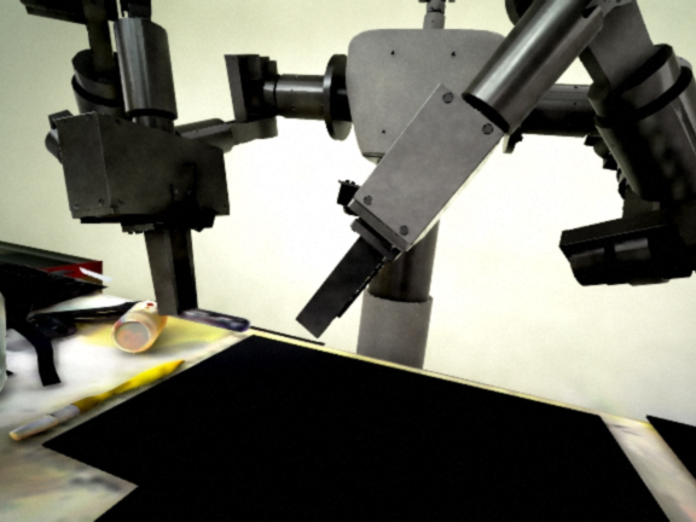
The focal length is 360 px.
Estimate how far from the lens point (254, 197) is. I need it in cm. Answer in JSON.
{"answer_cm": 212}
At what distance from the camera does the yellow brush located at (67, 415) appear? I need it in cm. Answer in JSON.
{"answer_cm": 42}
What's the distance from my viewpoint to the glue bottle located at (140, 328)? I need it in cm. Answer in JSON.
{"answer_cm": 59}
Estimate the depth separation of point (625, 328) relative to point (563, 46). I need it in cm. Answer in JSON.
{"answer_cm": 131}
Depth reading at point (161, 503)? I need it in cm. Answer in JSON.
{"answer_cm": 32}
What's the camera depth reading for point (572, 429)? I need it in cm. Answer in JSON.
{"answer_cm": 48}
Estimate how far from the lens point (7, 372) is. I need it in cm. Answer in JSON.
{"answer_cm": 50}
